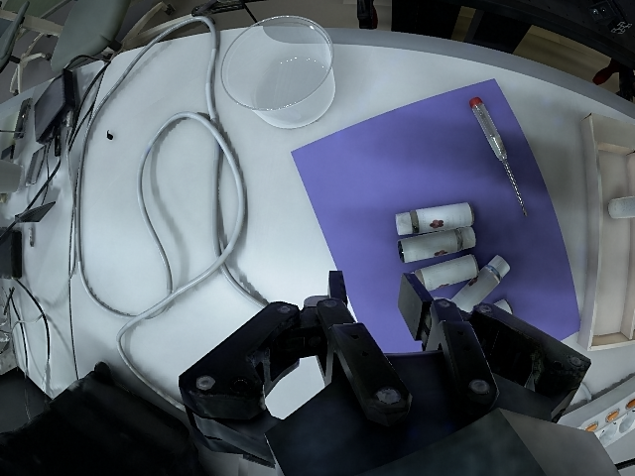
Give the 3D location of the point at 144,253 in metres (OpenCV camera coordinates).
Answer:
(-0.237, 0.021, 0.367)

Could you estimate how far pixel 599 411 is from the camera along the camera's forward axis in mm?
216

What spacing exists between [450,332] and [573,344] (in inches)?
13.32

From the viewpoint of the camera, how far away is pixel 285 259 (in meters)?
0.33

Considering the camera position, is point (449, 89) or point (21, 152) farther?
point (21, 152)

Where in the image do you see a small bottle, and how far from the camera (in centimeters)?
(446,244), 27.1 centimeters

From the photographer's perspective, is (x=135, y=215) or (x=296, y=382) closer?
(x=296, y=382)

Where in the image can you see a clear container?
(279, 92)

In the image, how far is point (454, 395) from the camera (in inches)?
2.63

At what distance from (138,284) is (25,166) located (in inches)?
19.15

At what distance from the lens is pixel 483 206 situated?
286 millimetres

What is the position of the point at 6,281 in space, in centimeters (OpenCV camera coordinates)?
(-80.4, 11.2, 47.7)

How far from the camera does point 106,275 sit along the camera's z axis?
38.4 cm

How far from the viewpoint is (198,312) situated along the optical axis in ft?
1.15

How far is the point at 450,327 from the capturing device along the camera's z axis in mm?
93

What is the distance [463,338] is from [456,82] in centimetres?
31.3

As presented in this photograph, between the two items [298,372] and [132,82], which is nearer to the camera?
[298,372]

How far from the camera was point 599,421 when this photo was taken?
210 millimetres

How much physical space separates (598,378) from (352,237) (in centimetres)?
40.0
